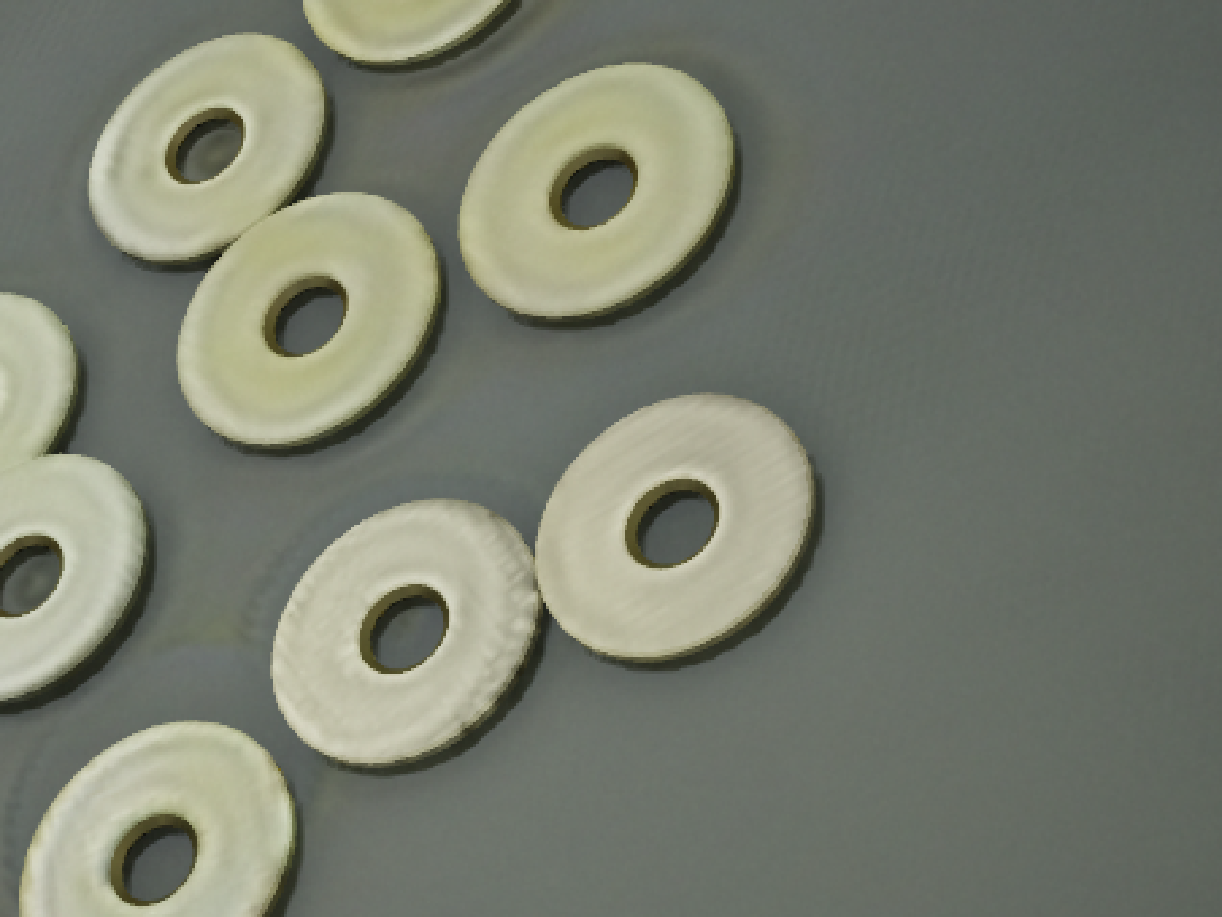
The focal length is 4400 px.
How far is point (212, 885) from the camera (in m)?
0.449
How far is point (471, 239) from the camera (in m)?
0.477
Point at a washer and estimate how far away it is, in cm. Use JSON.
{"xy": [133, 136], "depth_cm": 51.0}
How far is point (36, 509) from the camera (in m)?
0.487
